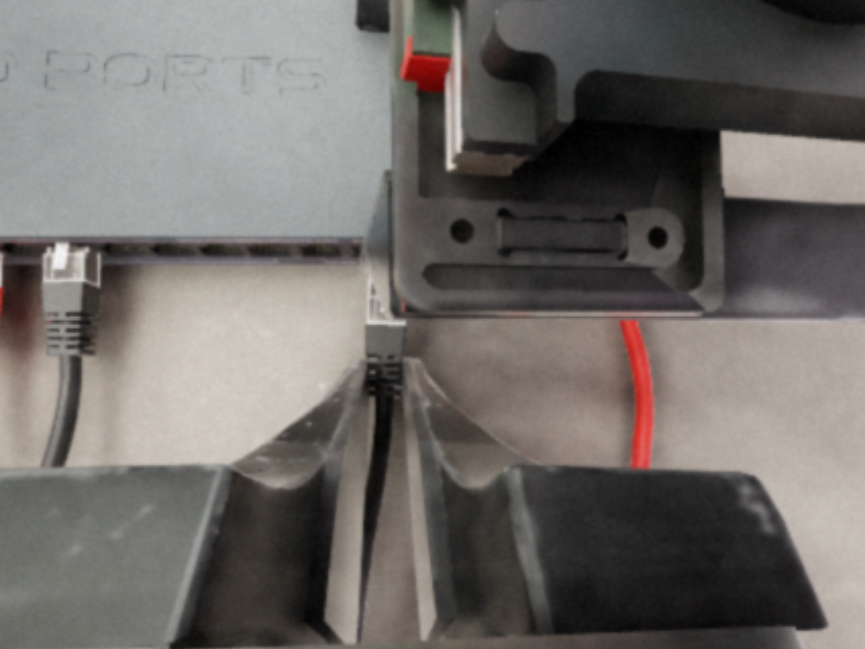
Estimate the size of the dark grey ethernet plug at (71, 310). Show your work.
Physical span ≈ 3.3 cm
Edge pixels: (71, 245), (71, 355)
Span in the image = 355 - 245 = 110 px
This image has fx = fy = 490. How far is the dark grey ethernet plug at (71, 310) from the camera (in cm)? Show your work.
Depth = focal length * physical span / span in the image = 490 * 3.3 / 110 = 14.7 cm
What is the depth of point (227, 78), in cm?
14.6
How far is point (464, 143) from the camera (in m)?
0.058
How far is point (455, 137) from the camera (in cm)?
6.0
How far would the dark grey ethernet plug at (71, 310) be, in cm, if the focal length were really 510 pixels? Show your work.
Depth = focal length * physical span / span in the image = 510 * 3.3 / 110 = 15.3 cm
